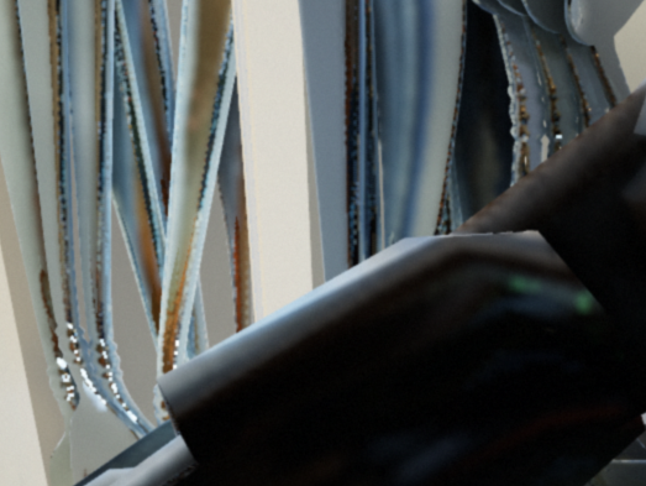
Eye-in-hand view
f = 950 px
camera to the cutlery @ (x=418, y=172) distance pls
A: 31.5 centimeters B: 16.9 centimeters
B
Next, the distance between pixel (x=127, y=76) and the cutlery @ (x=418, y=172).
A: 12.2 centimeters B: 5.9 centimeters
B
Compute the depth of the utensil @ (x=325, y=4) in camera coordinates.
A: 15.9 centimeters B: 10.5 centimeters C: 7.0 centimeters
A
Now find how far pixel (x=62, y=382) is from the utensil @ (x=325, y=4).
A: 10.5 centimeters B: 5.5 centimeters C: 38.3 centimeters D: 20.1 centimeters
A
